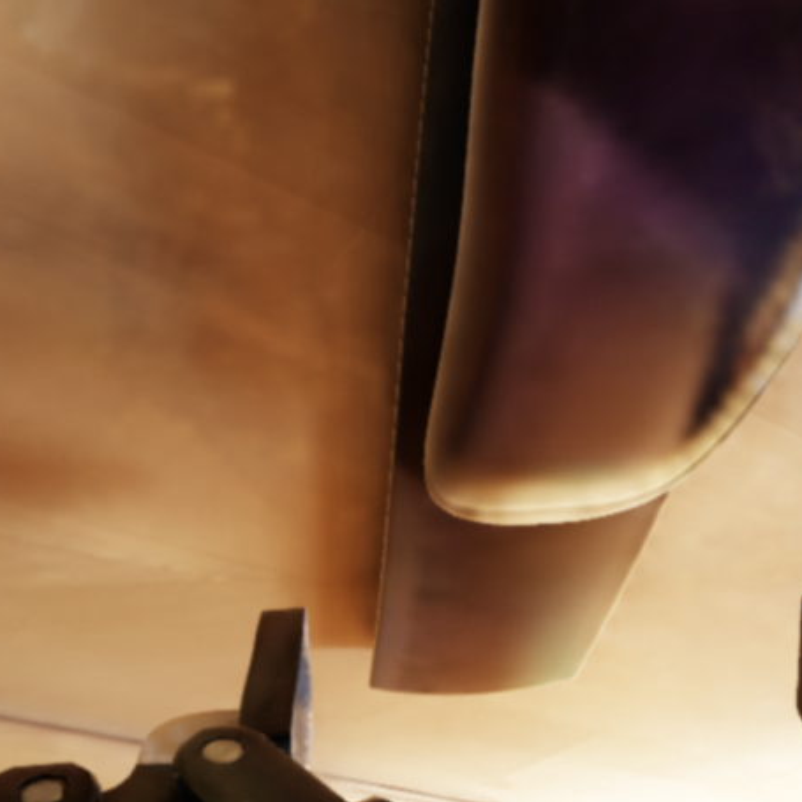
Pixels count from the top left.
> How would you describe where the spot at (473, 651) is, relative to the fingers, on all three gripper axes, in metres? Just the number. Use signs: + is right and up and forward.
(-0.008, -0.016, 0.024)
> How far away is the spot at (584, 601) from the hand's fingertips, in metres? Just the number.
0.019
> Quick sanity check: is the spot at (436, 623) closer than 0.04 meters to the end effector tips? Answer yes or no.
yes
